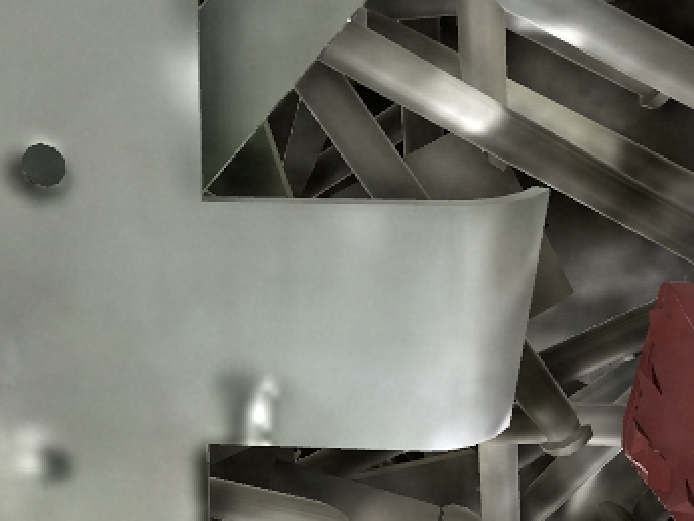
The z-distance from the camera to the surface at (210, 370) is 69 mm.
The real-world distance between the surface at (335, 431) and the surface at (210, 370) is approximately 12 mm.
In camera coordinates, the surface at (360, 150) has a depth of 72 mm.
The distance from the camera to the surface at (430, 517) is 81 mm.
The surface at (440, 7) and the surface at (364, 273) sit about 26 mm from each other.
The surface at (440, 7) is at a depth of 77 mm.
